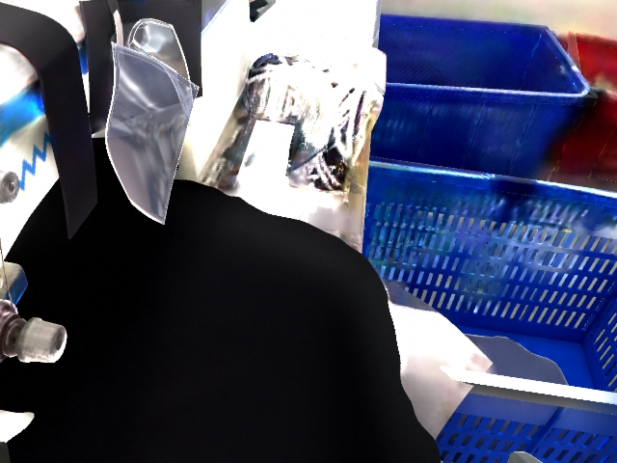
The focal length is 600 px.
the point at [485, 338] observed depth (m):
1.14
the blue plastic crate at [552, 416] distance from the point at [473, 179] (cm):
45
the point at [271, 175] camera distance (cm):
55
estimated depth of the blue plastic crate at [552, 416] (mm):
831
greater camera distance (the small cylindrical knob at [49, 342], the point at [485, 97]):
point at [485, 97]
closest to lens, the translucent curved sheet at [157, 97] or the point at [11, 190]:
point at [11, 190]
